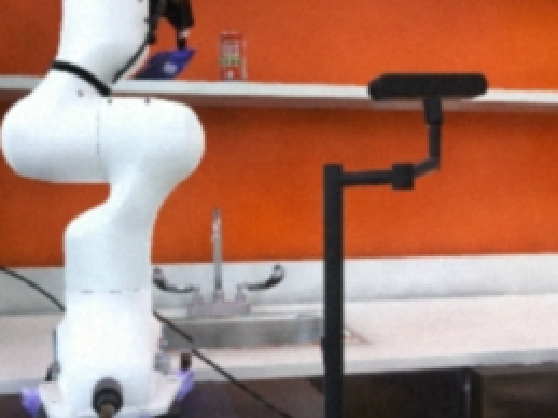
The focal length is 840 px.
1. What's the spatial distance between the red can near (227, 50) and the blue snack bag near (169, 70)?
approximately 0.13 meters
2. What distance is the blue snack bag near (169, 70) from the camera at?
approximately 1.79 meters
3. depth from camera for the red can near (227, 50)
approximately 1.82 meters
4. What's the distance to the spot at pixel (33, 276) from the camera position?
approximately 1.93 meters
5. Give me the depth of the spot at pixel (369, 210).
approximately 2.08 meters
6. Not the pixel distance, the real one: how far is the spot at pixel (33, 276) from the spot at pixel (48, 248)?
approximately 0.07 meters
